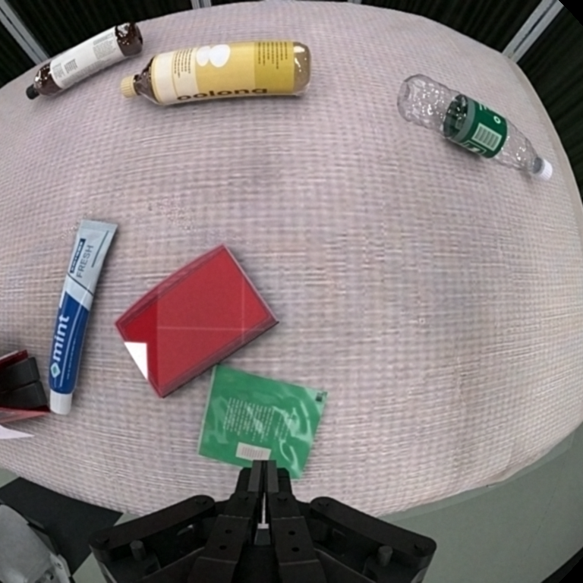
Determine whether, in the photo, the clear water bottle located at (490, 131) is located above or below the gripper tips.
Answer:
Above
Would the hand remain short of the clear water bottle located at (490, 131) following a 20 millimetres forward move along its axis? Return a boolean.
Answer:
True
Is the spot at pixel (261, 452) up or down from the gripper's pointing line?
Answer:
Down
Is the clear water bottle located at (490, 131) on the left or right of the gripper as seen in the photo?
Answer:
Right
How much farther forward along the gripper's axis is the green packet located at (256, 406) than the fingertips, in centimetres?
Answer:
About 8.4 centimetres
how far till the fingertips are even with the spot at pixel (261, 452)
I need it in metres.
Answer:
About 0.085 metres
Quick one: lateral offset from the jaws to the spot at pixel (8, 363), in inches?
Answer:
Left 12.6 inches
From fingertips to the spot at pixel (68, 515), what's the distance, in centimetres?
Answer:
About 44.7 centimetres
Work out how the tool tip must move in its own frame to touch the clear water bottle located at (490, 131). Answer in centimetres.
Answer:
Right 23.6 centimetres, up 28.2 centimetres, forward 3.6 centimetres
